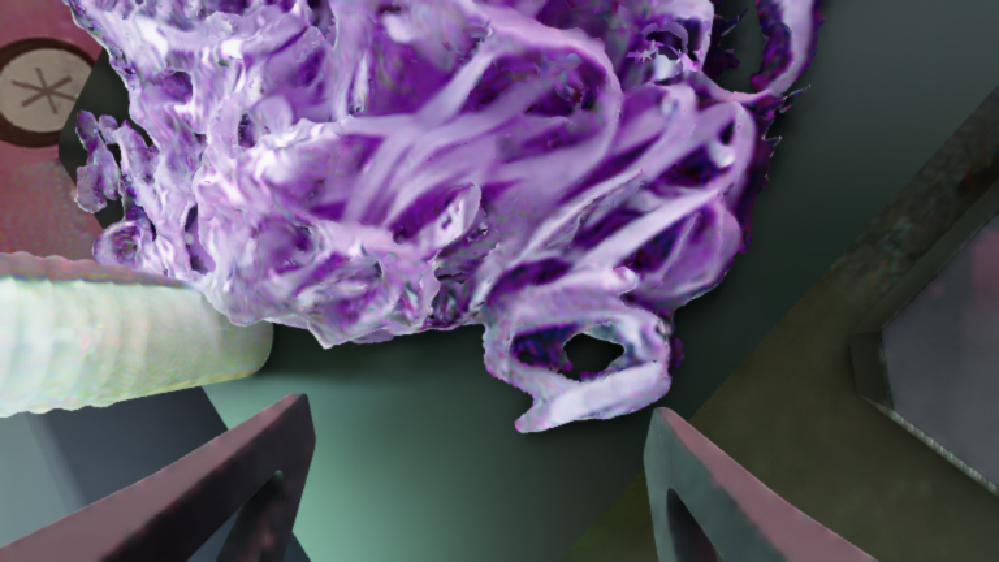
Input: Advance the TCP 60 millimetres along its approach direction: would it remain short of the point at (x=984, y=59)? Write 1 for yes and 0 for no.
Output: 1
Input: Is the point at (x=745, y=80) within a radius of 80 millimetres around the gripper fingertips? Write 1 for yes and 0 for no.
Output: 0
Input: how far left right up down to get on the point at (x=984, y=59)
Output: 154 millimetres to the right, 59 millimetres up
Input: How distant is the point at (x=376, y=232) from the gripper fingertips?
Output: 108 millimetres
